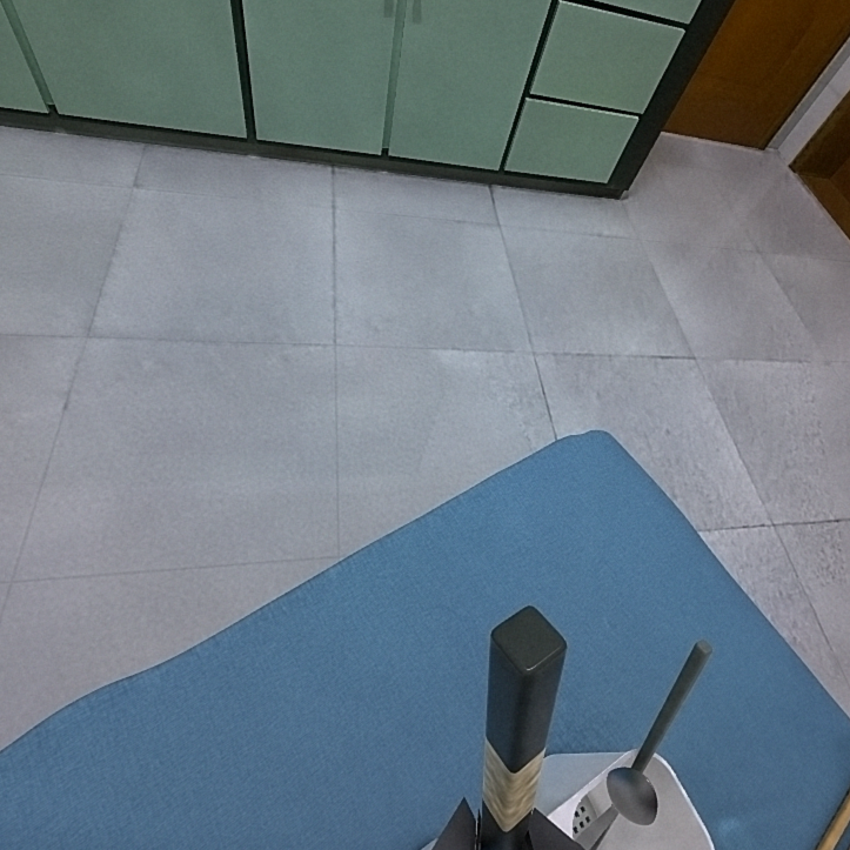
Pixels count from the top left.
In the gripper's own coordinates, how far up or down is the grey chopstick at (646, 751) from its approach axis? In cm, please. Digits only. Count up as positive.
-15.0

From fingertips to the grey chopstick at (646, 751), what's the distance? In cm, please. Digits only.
24.7

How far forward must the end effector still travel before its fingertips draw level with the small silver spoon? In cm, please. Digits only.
15.7

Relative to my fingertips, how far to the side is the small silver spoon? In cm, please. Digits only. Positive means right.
+7.9

